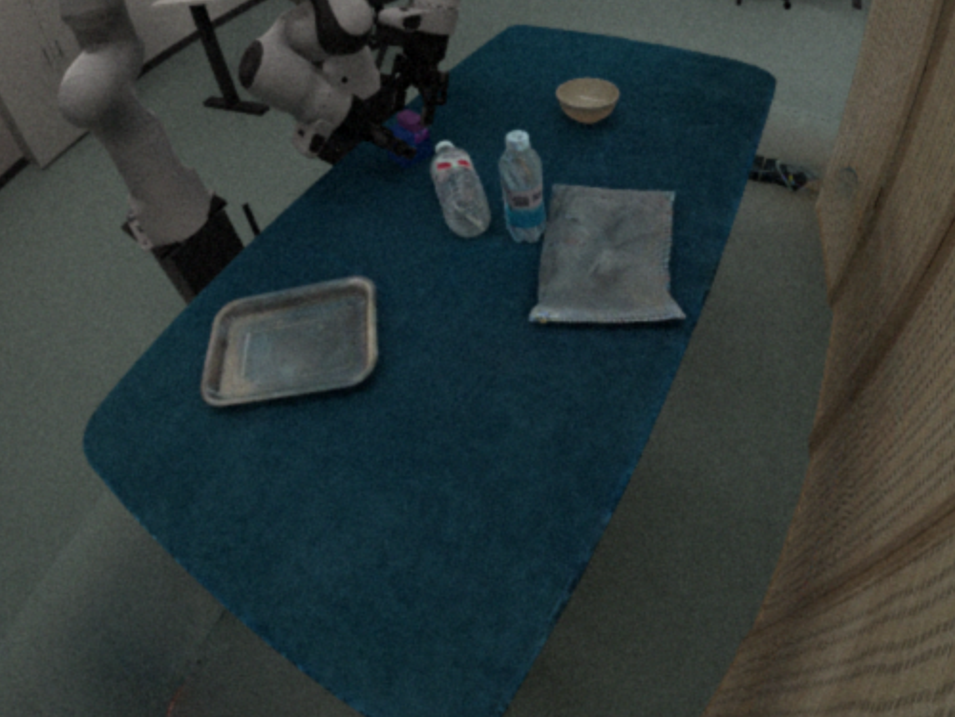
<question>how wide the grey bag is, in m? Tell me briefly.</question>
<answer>0.179 m or so.</answer>
